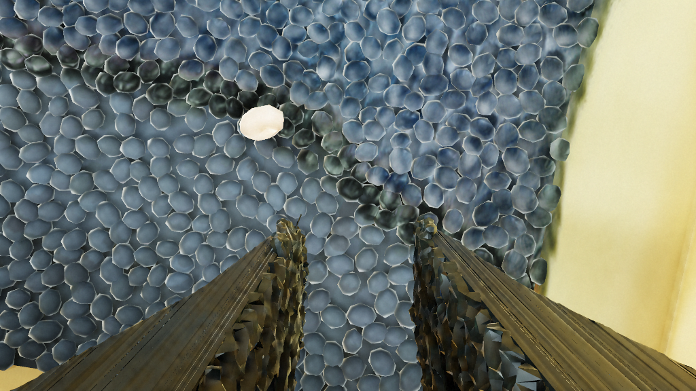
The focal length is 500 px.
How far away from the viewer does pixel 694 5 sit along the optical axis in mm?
117

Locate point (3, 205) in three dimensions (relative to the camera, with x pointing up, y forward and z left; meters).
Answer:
(-0.003, 0.172, 0.118)

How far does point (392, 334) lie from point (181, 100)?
0.359 feet

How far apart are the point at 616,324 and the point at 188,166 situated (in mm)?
140

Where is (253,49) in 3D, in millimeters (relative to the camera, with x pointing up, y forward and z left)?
(54, 183, 34)

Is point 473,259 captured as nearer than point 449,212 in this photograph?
Yes

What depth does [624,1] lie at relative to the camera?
0.146 metres

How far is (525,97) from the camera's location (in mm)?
164

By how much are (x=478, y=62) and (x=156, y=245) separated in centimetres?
13.0

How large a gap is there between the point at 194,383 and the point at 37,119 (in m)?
0.174

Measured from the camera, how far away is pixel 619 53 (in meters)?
0.143

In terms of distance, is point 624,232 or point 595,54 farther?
point 595,54

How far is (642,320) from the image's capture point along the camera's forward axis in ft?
0.373

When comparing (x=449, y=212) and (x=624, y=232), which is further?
(x=449, y=212)

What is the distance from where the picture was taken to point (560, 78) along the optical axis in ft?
0.539

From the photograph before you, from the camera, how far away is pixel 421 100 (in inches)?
6.71

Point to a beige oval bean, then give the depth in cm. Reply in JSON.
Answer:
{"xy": [262, 129], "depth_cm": 16.8}

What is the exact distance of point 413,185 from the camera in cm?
16.7
